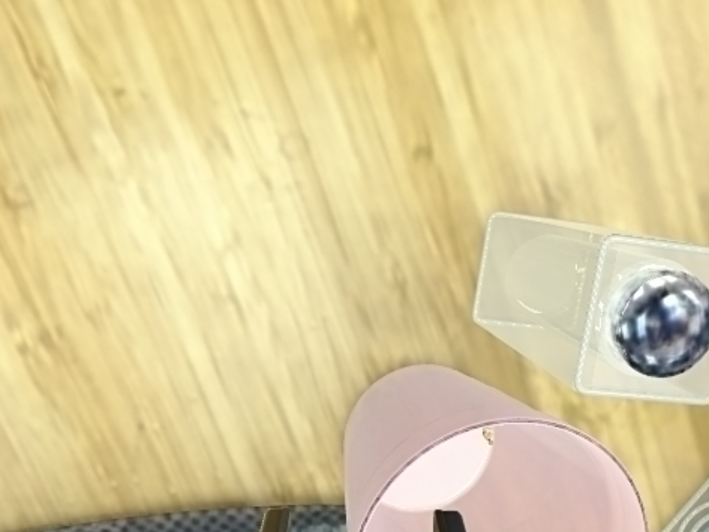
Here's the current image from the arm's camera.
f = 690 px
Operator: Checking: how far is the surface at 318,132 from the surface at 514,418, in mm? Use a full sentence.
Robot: A straight line from the surface at 318,132 to the surface at 514,418 would be 111 millimeters long.
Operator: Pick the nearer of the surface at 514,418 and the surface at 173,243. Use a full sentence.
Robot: Of the surface at 514,418 and the surface at 173,243, the lower depth value goes to the surface at 514,418.
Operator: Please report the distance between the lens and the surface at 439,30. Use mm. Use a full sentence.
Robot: The z-distance from the camera to the surface at 439,30 is 223 millimeters.
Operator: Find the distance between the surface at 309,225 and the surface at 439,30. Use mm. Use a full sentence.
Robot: As the crow flies, the surface at 309,225 to the surface at 439,30 is 75 millimeters.
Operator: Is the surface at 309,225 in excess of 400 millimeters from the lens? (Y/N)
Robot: N
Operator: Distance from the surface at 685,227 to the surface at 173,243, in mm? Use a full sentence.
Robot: Measured point to point, the surface at 173,243 and the surface at 685,227 are 177 millimeters apart.
